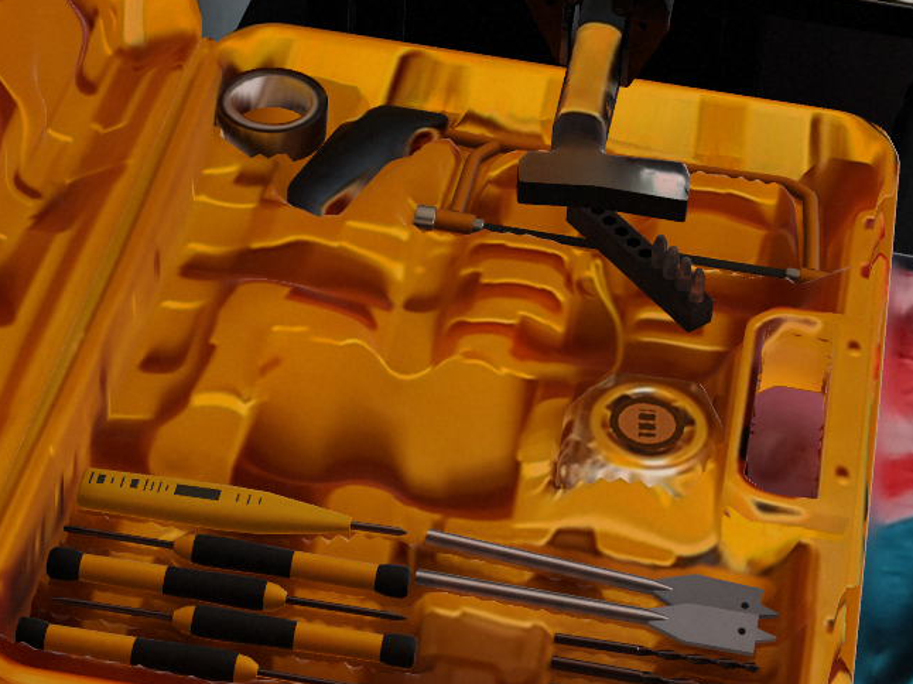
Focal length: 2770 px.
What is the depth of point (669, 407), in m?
1.013
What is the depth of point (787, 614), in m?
0.960
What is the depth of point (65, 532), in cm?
97.0
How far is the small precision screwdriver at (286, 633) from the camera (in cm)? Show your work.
True size ≈ 12.6 cm
Opposite edges: (49, 599), (416, 653)
Size in pixels = √((416 - 49)² + (653 - 599)²) = 371 px
Depth = focal length · true size / size in pixels = 2770 · 12.6 / 371 = 94.1 cm
